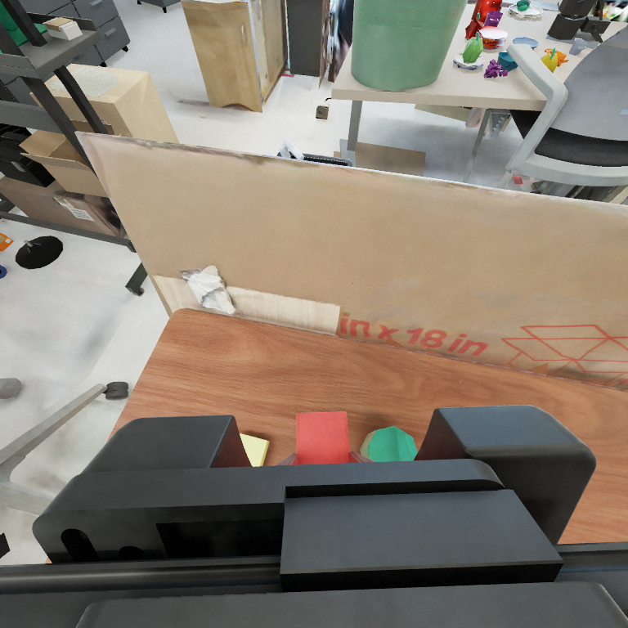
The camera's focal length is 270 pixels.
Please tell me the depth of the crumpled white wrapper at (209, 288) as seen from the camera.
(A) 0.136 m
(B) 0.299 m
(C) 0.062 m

B

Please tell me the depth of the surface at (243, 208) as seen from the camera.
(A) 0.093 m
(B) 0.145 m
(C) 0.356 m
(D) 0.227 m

D

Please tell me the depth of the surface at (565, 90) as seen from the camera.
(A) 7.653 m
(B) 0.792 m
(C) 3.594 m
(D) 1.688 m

B

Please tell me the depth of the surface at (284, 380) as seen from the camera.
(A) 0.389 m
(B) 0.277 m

B

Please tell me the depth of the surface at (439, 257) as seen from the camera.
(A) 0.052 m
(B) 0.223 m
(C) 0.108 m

B

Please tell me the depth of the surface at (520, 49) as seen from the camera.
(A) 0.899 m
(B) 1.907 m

A

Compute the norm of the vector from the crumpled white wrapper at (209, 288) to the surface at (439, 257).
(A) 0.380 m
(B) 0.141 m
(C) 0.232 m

C

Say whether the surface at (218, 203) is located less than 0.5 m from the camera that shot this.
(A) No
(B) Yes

B

